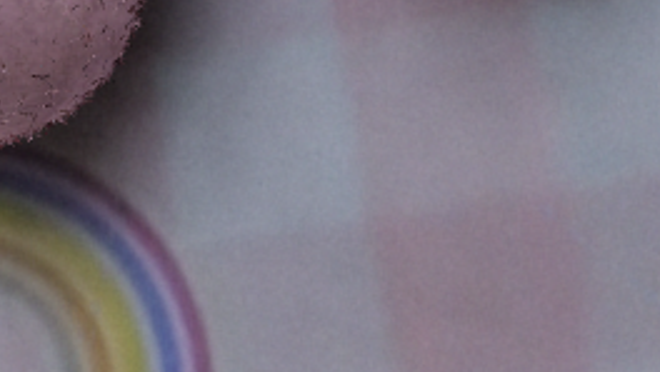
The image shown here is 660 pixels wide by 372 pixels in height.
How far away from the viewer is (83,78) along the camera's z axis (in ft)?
0.579

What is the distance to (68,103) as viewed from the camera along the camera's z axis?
7.01 inches

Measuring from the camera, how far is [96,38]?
0.570ft

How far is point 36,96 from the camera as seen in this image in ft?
0.567

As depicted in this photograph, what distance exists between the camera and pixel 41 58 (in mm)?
169
